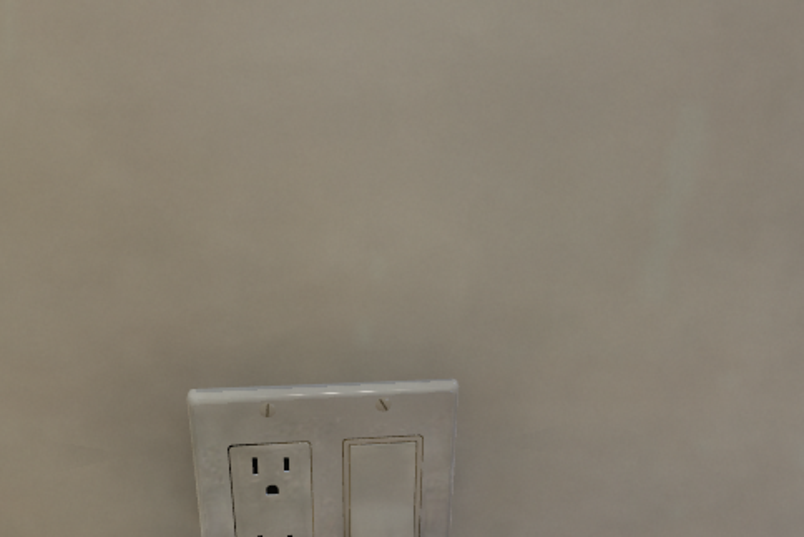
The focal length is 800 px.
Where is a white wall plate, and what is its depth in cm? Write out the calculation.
Position in the image: (291, 531)
Endpoints: (197, 501), (453, 491)
Apparent size = sqrt((453 - 197)^2 + (501 - 491)^2) = 256 px
Real size ≈ 10.7 cm
Distance = focal length * real size / apparent size = 800 * 10.7 / 256 = 33.4 cm
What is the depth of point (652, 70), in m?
0.279
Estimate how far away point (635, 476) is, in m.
0.353
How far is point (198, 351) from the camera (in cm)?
30.9
